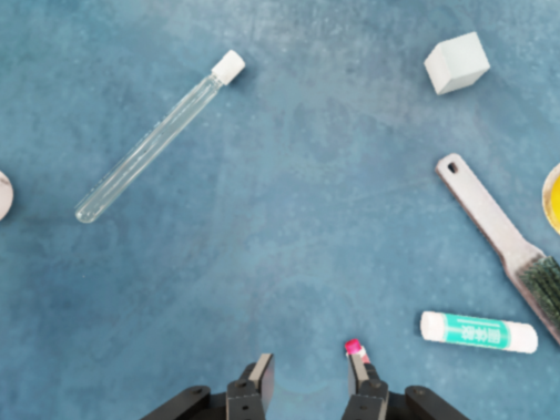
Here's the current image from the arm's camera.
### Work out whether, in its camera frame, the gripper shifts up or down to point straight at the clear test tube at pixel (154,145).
up

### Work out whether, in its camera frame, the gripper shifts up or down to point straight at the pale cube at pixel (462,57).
up

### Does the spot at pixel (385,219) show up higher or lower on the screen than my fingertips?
higher

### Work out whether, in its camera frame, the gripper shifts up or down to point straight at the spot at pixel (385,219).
up

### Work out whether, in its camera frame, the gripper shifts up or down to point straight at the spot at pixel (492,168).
up

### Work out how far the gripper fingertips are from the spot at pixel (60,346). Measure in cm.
26.1

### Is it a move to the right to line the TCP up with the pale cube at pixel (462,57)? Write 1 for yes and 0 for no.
1

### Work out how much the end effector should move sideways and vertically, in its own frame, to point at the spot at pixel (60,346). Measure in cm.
left: 23.4 / down: 2.2

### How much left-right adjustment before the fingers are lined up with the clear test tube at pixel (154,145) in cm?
left: 14.9

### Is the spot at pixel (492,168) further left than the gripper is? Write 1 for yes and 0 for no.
0

